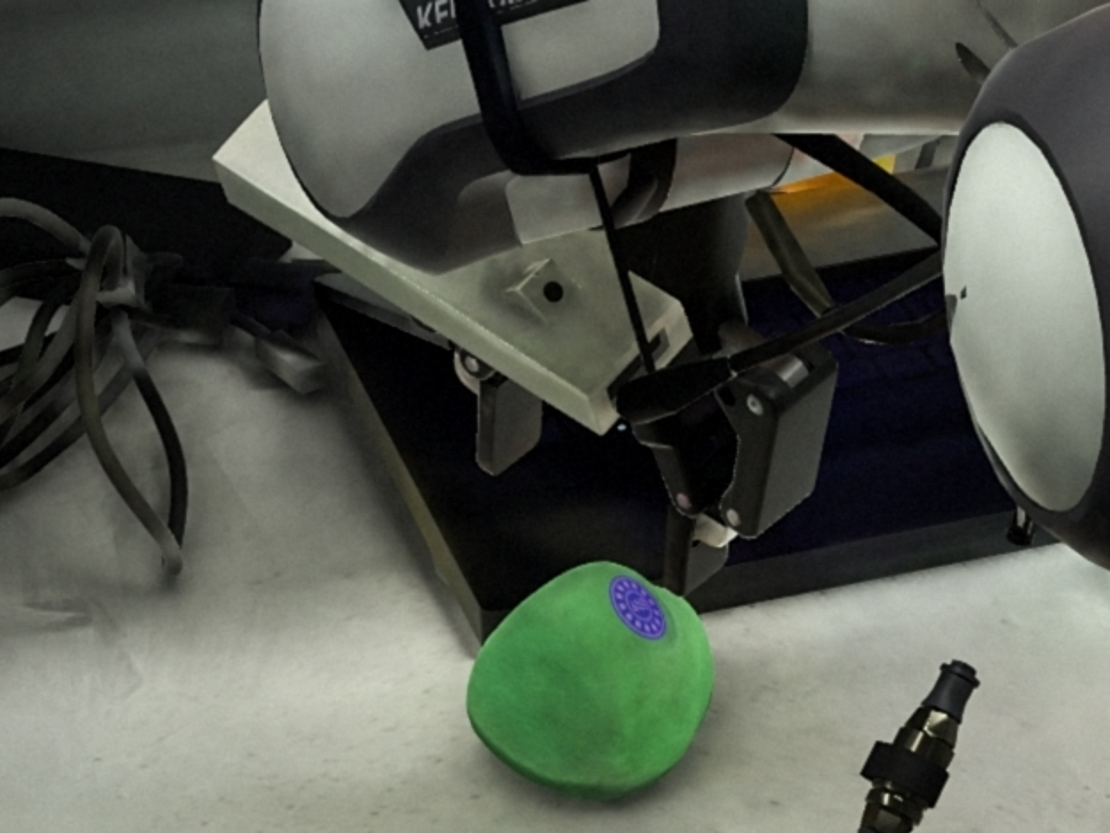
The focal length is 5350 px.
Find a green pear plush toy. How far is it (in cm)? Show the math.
Location: (574, 686)
Edges: (536, 783), (648, 582)
Apparent size = sqrt((648 - 536)^2 + (783 - 582)^2) = 230 px
True size: about 7.0 cm
Depth = focal length * true size / apparent size = 5350 * 7.0 / 230 = 162.8 cm
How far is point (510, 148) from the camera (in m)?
1.188
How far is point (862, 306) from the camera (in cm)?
135.2
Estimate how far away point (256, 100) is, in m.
2.014
